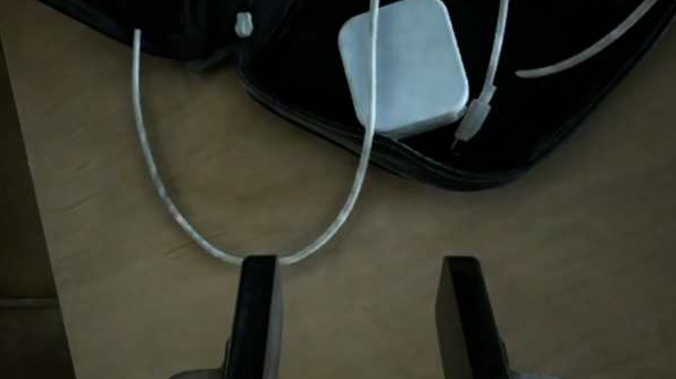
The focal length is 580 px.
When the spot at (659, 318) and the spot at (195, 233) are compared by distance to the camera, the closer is the spot at (659, 318).
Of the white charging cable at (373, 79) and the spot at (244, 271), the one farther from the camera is the white charging cable at (373, 79).
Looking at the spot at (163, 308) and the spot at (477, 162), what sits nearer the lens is the spot at (477, 162).
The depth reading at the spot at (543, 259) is twenty-two centimetres.
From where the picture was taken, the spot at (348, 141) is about twenty-three centimetres away.
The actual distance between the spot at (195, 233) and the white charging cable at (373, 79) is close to twelve centimetres.
